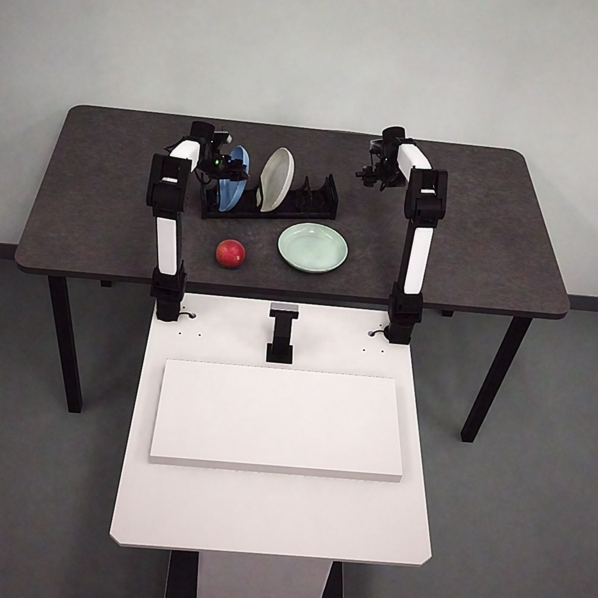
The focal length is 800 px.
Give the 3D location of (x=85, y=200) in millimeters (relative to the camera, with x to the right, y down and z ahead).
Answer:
(-622, -288, 2328)

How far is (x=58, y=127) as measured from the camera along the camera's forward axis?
2.73 m

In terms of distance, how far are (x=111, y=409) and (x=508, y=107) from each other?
1.68 meters

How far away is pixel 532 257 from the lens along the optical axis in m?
2.38

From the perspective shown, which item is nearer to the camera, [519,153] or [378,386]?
[378,386]

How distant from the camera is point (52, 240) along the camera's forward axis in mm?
2195

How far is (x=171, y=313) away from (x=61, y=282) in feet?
1.39

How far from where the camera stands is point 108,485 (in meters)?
2.53

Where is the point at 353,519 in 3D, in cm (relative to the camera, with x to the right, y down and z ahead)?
(11.6, 47.3, 171.5)

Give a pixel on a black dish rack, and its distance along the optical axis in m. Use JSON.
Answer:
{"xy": [315, 201], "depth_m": 2.427}

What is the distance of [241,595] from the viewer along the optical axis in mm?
1970

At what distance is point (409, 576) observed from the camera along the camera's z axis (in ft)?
8.00

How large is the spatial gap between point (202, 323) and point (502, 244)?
37.69 inches

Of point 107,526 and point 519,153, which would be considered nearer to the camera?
point 107,526

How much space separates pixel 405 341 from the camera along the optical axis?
6.802ft

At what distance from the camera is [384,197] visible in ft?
8.21

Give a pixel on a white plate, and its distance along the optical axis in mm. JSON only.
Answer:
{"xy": [276, 185], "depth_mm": 2356}

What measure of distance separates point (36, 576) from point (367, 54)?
1.86 m

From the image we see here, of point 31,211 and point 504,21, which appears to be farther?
point 504,21

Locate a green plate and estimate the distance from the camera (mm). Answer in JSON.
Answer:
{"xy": [312, 251], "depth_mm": 2282}

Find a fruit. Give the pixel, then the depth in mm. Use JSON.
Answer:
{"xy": [226, 253], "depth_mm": 2152}
